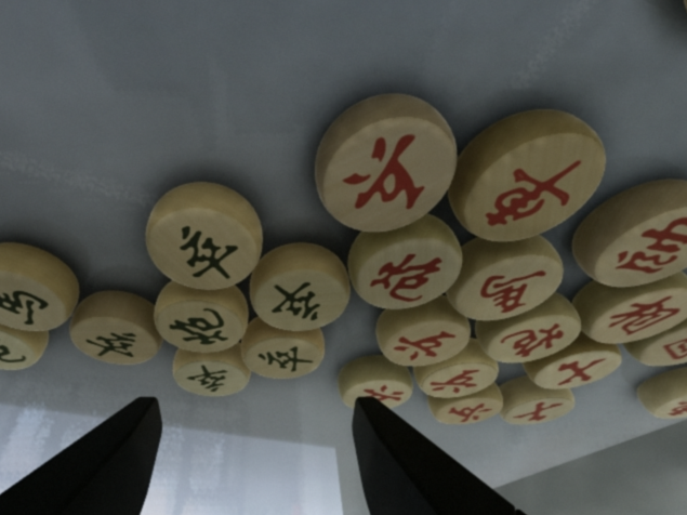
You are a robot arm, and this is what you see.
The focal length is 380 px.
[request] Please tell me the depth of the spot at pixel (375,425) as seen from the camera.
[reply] 7.0 cm
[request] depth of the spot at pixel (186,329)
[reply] 13.4 cm
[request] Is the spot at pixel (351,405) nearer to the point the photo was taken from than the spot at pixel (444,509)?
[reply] No
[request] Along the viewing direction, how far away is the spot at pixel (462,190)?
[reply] 11.4 cm
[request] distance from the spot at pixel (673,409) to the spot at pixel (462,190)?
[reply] 20.8 cm
